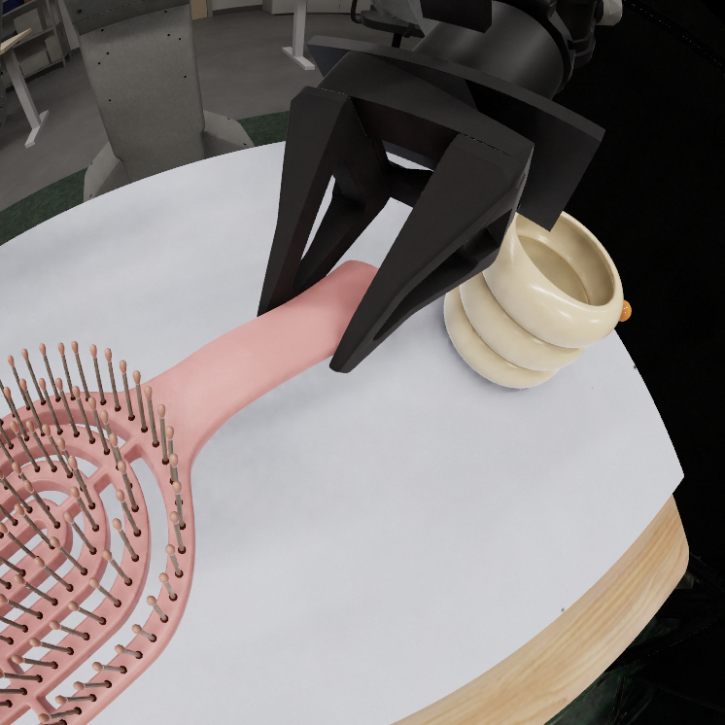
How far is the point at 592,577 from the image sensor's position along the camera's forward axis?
0.201 metres

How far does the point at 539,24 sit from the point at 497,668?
35.5 centimetres

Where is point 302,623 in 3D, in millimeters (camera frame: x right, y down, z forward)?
(-31, 146, 166)

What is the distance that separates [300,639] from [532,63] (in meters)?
0.286

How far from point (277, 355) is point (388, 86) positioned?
0.087 m

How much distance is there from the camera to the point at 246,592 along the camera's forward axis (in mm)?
169

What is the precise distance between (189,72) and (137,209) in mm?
402

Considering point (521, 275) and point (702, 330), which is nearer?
point (521, 275)

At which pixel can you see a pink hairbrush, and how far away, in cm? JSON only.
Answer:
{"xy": [227, 380], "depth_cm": 8.1}

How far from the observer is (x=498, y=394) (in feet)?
0.819

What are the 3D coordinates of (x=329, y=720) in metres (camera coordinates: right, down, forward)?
(-0.013, 0.209, 0.140)

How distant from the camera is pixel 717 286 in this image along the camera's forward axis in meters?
0.657

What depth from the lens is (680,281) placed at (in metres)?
0.764

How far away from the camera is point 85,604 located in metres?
0.140

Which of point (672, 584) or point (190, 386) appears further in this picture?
point (672, 584)

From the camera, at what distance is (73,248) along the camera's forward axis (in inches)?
9.62

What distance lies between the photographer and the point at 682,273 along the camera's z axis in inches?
29.44

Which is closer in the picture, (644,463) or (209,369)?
(209,369)
